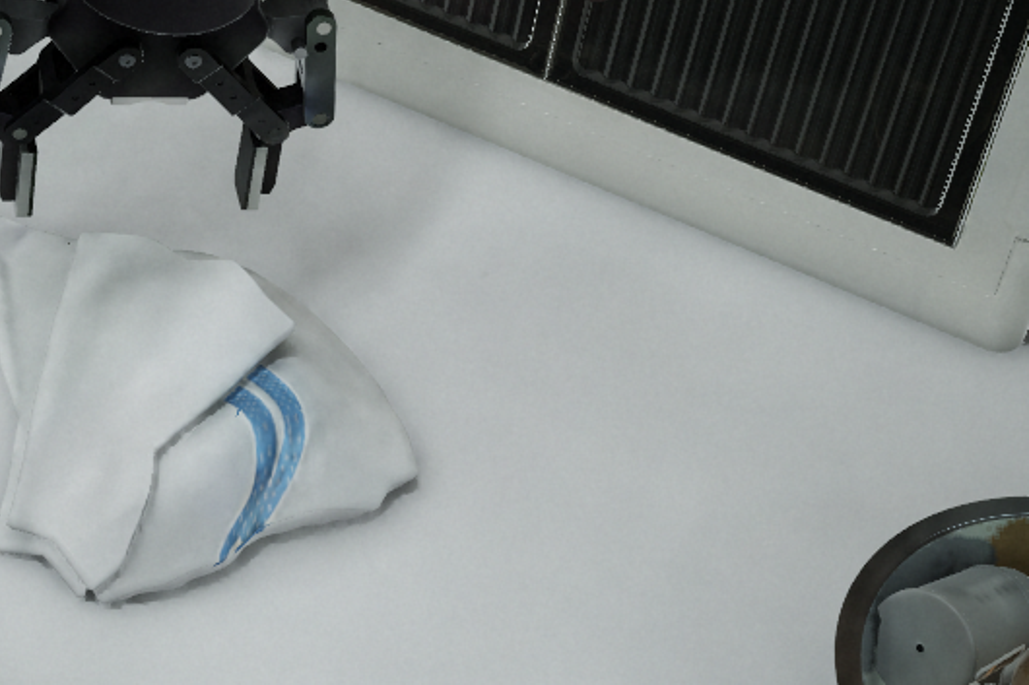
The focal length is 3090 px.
the white towel how wide
5.8 inches.
The white towel is how far from the camera?
46.7 inches.
